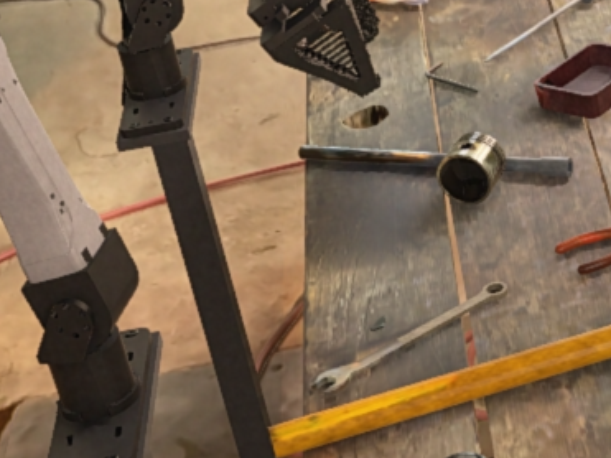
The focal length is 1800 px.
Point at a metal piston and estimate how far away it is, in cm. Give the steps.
Pixel: (461, 178)
Endpoints: (451, 199), (492, 137)
Span in pixels = sqrt((492 - 451)^2 + (199 - 137)^2) = 74 px
Real span ≈ 7.1 cm
Depth = focal length * real span / span in pixels = 1800 * 7.1 / 74 = 172.7 cm
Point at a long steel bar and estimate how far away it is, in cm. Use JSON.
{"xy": [366, 157], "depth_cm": 181.4}
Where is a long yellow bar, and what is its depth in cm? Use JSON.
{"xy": [348, 425], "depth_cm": 140.3}
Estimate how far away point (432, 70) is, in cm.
199.0
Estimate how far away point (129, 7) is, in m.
1.96
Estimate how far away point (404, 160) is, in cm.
179.7
